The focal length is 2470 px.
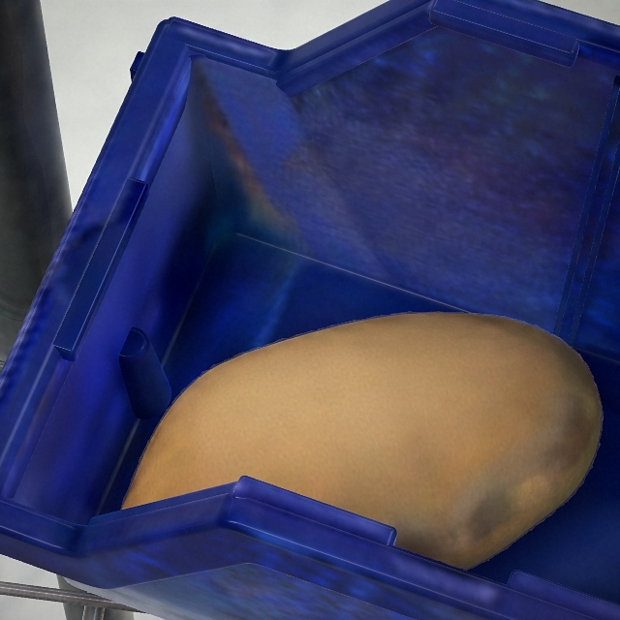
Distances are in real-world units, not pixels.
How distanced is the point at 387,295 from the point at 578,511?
0.08m

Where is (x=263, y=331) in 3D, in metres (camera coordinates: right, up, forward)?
(-0.013, -0.006, 0.657)

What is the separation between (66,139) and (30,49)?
3.146 feet

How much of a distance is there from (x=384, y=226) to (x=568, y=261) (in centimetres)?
5.0

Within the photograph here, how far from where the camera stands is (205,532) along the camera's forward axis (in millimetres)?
502

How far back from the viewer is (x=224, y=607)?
58.2cm

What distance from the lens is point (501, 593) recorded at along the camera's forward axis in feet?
1.60

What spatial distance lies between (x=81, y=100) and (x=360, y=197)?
0.90m

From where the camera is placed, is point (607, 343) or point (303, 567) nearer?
point (303, 567)

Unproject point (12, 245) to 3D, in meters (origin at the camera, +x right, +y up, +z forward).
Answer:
(-0.075, 0.016, 0.621)

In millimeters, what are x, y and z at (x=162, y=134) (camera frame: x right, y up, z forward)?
(-36, 43, 604)

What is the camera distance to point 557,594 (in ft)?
1.60

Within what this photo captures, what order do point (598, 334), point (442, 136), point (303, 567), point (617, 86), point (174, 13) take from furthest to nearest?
1. point (174, 13)
2. point (598, 334)
3. point (442, 136)
4. point (617, 86)
5. point (303, 567)

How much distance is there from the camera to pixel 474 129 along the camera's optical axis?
587mm

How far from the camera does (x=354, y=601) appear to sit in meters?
0.53

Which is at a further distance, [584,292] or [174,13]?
[174,13]

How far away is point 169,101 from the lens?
1.979 feet

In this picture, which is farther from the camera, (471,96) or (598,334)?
(598,334)

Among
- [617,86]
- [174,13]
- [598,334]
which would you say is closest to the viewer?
[617,86]

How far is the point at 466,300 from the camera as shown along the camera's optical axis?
0.66 metres

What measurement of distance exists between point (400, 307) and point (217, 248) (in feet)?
0.17

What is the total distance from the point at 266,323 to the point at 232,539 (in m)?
0.16

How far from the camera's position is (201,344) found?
0.66 m
